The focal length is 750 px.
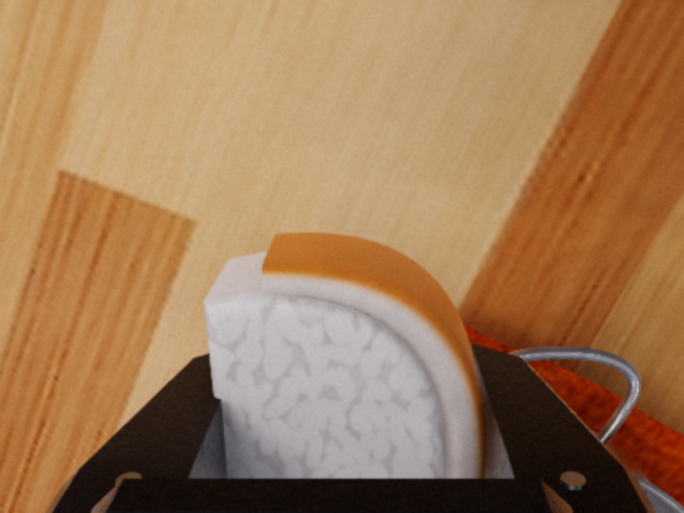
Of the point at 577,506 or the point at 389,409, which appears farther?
the point at 389,409

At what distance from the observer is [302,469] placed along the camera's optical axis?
99 mm

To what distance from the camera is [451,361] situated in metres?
0.092

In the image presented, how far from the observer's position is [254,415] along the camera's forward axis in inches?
3.81

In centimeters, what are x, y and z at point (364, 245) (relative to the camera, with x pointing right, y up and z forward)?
(0.3, 0.1, 10.2)

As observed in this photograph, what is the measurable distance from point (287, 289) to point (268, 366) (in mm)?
10

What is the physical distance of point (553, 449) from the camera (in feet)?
0.271

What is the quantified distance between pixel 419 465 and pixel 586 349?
58 millimetres

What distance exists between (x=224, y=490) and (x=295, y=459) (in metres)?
0.057

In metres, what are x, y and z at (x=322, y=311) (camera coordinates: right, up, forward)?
(-0.002, -0.007, 0.092)

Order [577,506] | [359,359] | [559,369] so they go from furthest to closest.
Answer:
[559,369] → [359,359] → [577,506]

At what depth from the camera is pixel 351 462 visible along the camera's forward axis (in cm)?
9.8

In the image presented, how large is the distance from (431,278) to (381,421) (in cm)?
2.1

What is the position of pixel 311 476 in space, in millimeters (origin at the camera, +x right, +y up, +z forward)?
(-4, -29, 99)

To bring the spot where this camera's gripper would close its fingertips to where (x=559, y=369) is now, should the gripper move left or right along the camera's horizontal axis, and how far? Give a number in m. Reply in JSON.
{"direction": "right", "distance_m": 0.049}

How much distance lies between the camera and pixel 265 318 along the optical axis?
92mm

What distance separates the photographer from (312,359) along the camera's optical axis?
0.308ft

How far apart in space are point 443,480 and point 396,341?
0.163 ft

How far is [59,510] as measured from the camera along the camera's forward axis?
0.075 metres

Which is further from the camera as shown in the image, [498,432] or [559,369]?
[559,369]

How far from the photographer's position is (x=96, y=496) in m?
0.077

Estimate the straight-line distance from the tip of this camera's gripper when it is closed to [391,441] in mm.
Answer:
19

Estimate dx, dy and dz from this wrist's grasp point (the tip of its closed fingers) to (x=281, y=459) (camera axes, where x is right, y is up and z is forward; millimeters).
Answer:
(-10, -1, -17)

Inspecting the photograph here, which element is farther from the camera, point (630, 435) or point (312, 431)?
point (630, 435)

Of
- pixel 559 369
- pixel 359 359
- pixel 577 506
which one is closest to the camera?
pixel 577 506

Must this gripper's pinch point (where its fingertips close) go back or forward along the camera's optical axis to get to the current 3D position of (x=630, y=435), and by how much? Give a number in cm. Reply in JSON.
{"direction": "forward", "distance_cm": 6.0}

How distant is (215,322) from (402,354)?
23 mm
